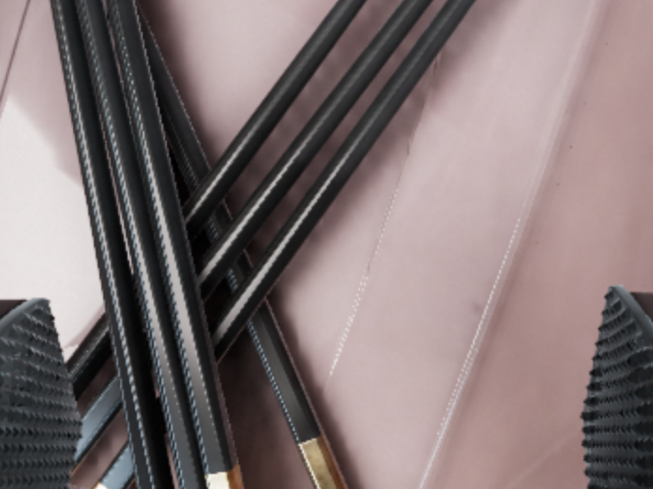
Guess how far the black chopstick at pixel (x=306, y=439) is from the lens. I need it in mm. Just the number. 209
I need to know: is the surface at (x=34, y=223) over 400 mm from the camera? nope
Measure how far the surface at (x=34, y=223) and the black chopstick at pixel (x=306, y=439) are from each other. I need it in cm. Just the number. 8.6
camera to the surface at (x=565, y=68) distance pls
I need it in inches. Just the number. 8.0
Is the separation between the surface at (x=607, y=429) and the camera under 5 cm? nope
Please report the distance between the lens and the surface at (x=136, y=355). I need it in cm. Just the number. 19.7
